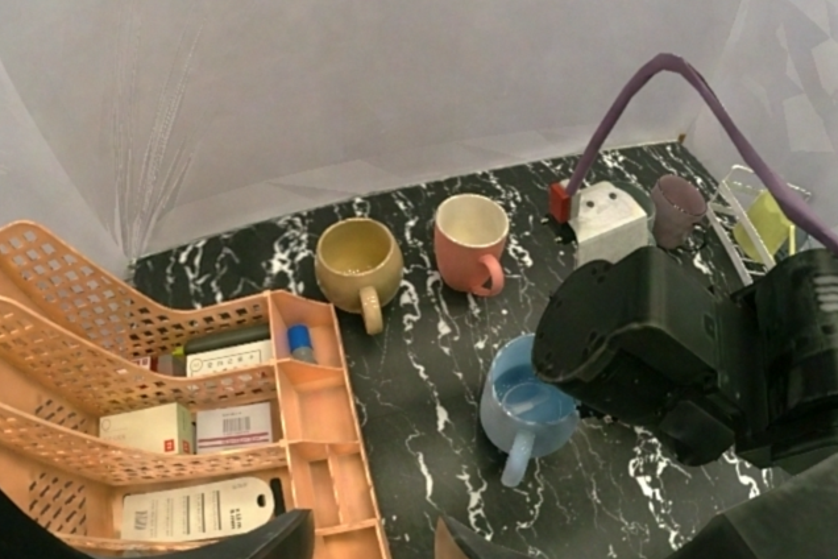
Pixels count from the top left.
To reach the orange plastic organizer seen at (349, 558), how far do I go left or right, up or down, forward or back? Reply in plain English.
31 mm to the left, 271 mm down and 135 mm forward in the hand's frame.
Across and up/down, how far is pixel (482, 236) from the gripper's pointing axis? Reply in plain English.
To line the gripper up with pixel (482, 236) in its own frame, it should move 128 mm to the right and 29 mm down.
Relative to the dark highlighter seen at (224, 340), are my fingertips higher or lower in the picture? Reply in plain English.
The fingertips are lower in the picture.
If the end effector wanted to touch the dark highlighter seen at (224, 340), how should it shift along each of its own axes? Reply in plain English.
The hand-frame displacement from the fingertips to the dark highlighter seen at (224, 340) is 178 mm to the left, 119 mm down and 304 mm forward.
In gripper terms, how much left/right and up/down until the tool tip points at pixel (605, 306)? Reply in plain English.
86 mm to the right and 44 mm up to line up with pixel (605, 306).
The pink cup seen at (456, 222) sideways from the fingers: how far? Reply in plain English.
It comes to 92 mm to the right.
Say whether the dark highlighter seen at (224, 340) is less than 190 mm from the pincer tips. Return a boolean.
False
